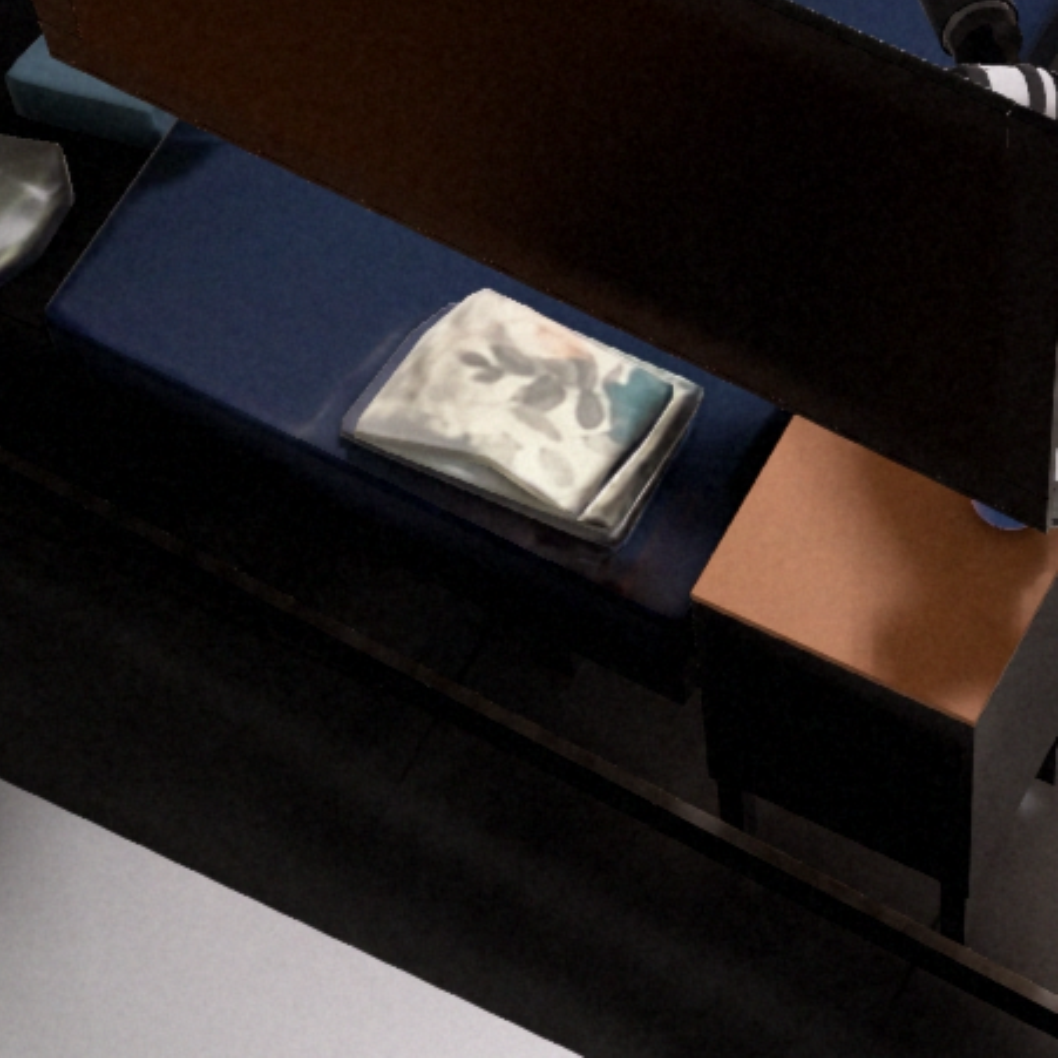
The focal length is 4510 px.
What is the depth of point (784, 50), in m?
3.23
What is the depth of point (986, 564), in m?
4.18
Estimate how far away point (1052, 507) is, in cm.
361.3
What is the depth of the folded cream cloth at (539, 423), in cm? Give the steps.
True size ≈ 24.2 cm
Endpoints: (411, 356), (621, 467)
Apparent size = √((621 - 411)² + (467 - 356)²) = 238 px
Depth = focal length · true size / apparent size = 4510 · 24.2 / 238 = 458.6 cm
